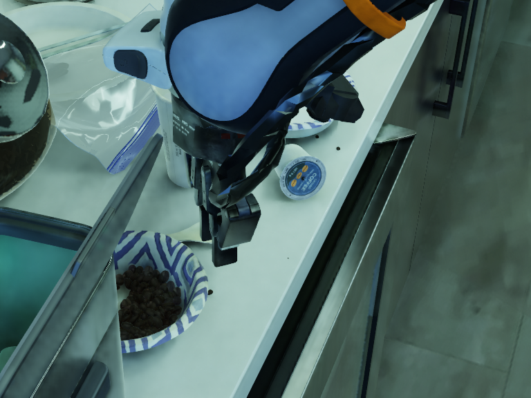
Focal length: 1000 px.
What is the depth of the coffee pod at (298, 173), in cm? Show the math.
Actual size ≈ 4.9 cm
Opposite edges: (284, 194), (311, 155)
Apparent size = √((311 - 284)² + (194 - 155)²) = 47 px
Distance from the camera = focal length × actual size / apparent size = 1000 × 4.9 / 47 = 104.3 cm
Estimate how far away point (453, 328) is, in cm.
208.1
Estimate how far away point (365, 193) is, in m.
1.15
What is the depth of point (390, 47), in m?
1.28
